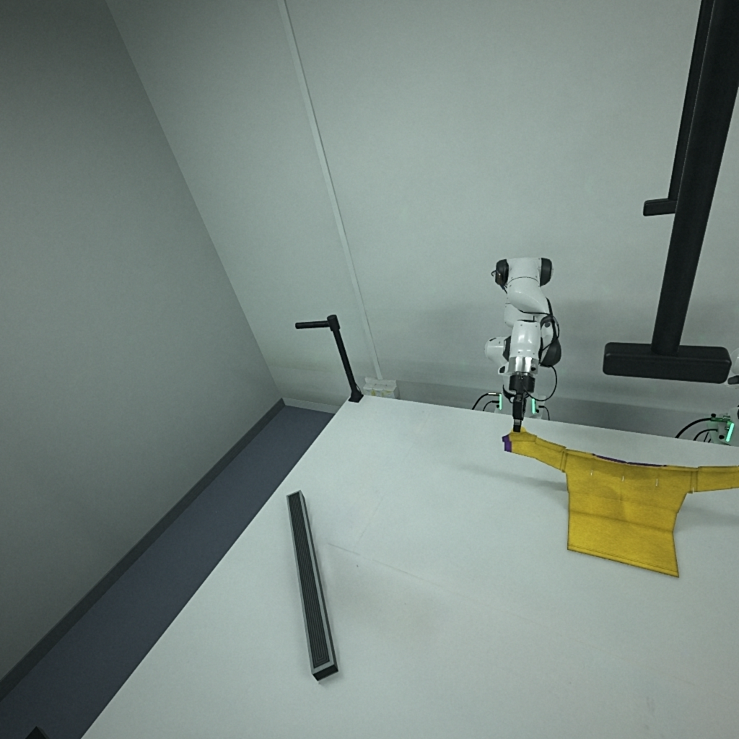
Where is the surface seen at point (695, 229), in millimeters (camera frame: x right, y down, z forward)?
(260, -111, 308)

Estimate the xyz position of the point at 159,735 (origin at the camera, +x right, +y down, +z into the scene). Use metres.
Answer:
(-0.540, 0.942, 0.995)

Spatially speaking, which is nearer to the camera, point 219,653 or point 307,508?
point 219,653

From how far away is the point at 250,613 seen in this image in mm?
1204

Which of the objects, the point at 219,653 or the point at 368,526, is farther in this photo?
the point at 368,526

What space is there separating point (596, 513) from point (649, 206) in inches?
34.99

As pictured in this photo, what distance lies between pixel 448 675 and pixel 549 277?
131.9 centimetres

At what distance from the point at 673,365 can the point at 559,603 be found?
0.942m

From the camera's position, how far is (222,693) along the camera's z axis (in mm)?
1041

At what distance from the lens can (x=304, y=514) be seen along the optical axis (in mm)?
1410

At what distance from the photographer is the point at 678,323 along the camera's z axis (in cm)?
35.2

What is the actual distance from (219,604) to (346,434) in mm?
813

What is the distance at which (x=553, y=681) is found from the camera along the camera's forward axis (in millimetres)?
905

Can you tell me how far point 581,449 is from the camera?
1.431m

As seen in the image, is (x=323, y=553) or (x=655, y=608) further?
(x=323, y=553)

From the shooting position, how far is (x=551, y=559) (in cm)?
113.2

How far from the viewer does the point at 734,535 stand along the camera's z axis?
107.5 cm
